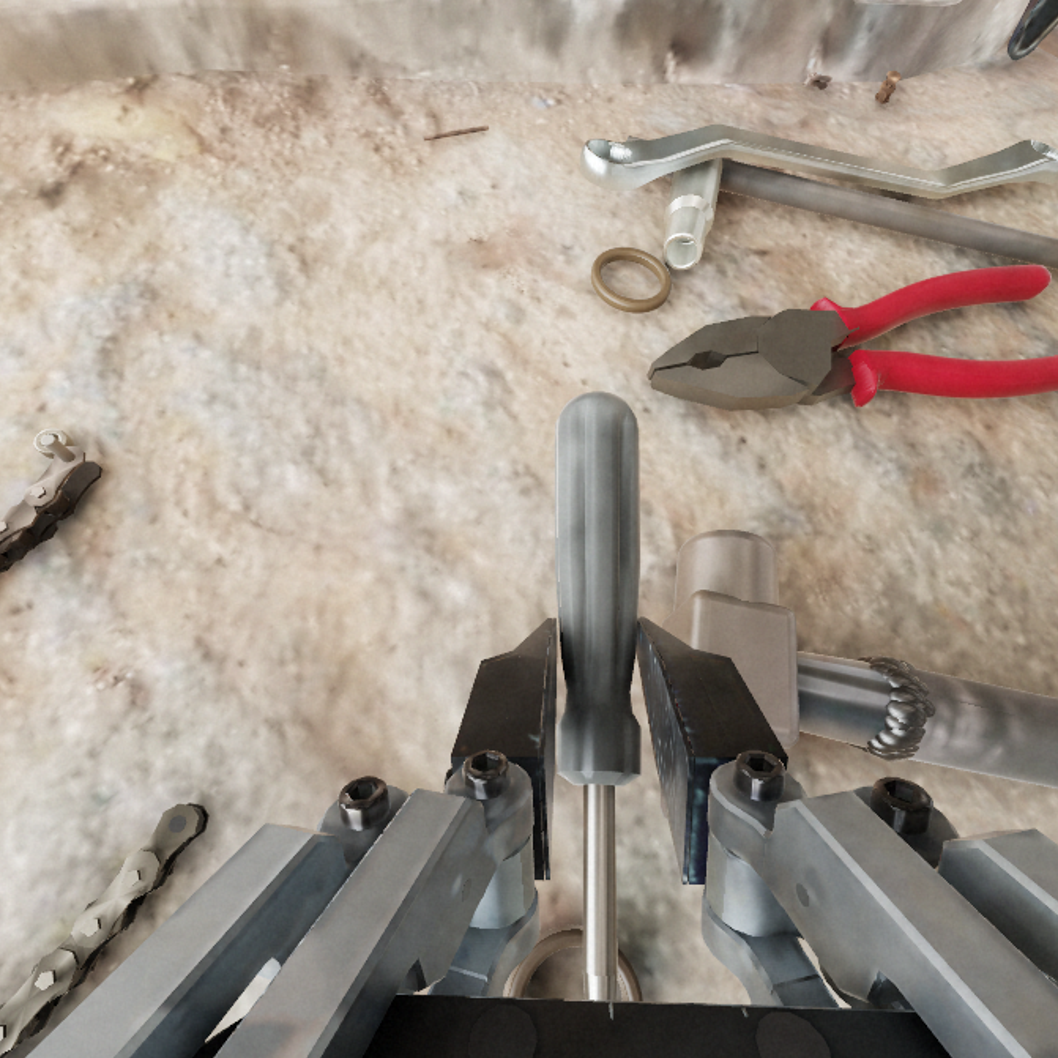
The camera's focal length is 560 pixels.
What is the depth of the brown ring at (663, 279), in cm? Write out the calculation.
True size ≈ 3.3 cm
Opposite edges: (594, 261), (666, 297)
Size in pixels = √((666 − 594)² + (297 − 261)²) = 80 px
Depth = focal length × true size ÷ size in pixels = 560 × 3.3 ÷ 80 = 23.1 cm
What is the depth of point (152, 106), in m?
0.227
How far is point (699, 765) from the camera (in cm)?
6.9
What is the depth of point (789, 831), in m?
0.051
